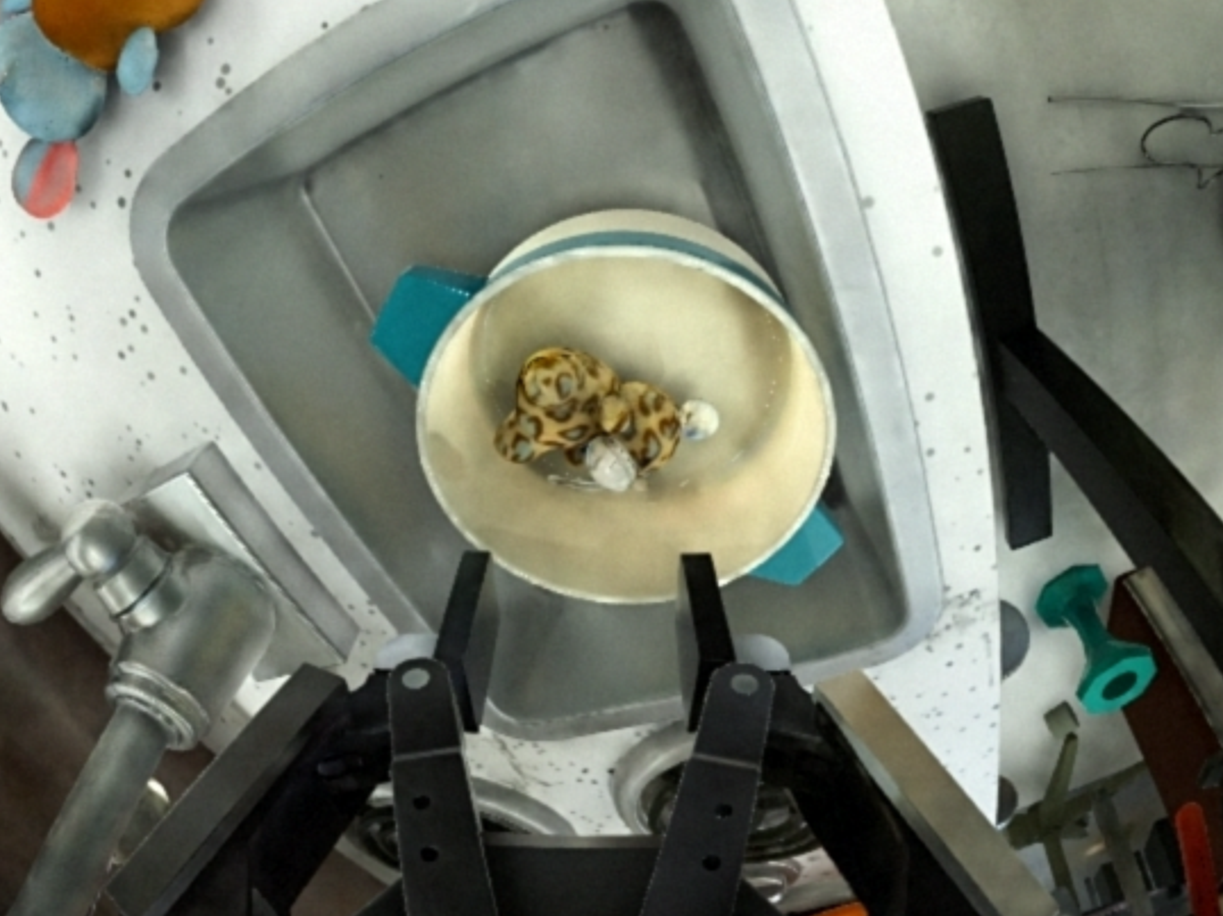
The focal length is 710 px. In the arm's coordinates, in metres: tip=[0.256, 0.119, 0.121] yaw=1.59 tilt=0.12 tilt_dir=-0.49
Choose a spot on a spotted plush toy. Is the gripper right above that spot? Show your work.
Spotted plush toy: at (580, 410)
Going straight down, the gripper lands at: (605, 425)
Gap right in the picture ≈ -0.008 m
Gap up in the picture ≈ 0.002 m
Picture right, in the arm's axes = (cos(yaw), sin(yaw)) = (cos(1.59), sin(1.59)) = (-0.019, 1.000)
Picture up, in the arm's axes = (-sin(yaw), cos(yaw)) = (-1.000, -0.019)
Move = gap right × picture right + gap up × picture up = -0.008 × (-0.019, 1.000) + 0.002 × (-1.000, -0.019) = (-0.002, -0.008) m
Goal = tip + move = (0.256, 0.119) + (-0.002, -0.008) = (0.254, 0.111) m
Length of the move = √((-0.002)² + (-0.008)²) = 0.008 m
Lined up (within 0.02 m)? 0.008 < 0.02, so yes
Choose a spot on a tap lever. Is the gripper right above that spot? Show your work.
Tap lever: at (94, 528)
Going straight down, the gripper lands at: (605, 425)
Gap right in the picture ≈ -0.144 m
Gap up in the picture ≈ 0.006 m (measured parallel to the ground, though from here the point appears below the landing spot)
Picture right, in the arm's axes = (cos(yaw), sin(yaw)) = (cos(1.59), sin(1.59)) = (-0.019, 1.000)
Picture up, in the arm's axes = (-sin(yaw), cos(yaw)) = (-1.000, -0.019)
Move = gap right × picture right + gap up × picture up = -0.144 × (-0.019, 1.000) + 0.006 × (-1.000, -0.019) = (-0.003, -0.144) m
Goal = tip + move = (0.256, 0.119) + (-0.003, -0.144) = (0.253, -0.025) m
Length of the move = √((-0.003)² + (-0.144)²) = 0.144 m
Lined up (within 0.02 m)? 0.144 ≥ 0.02, so no
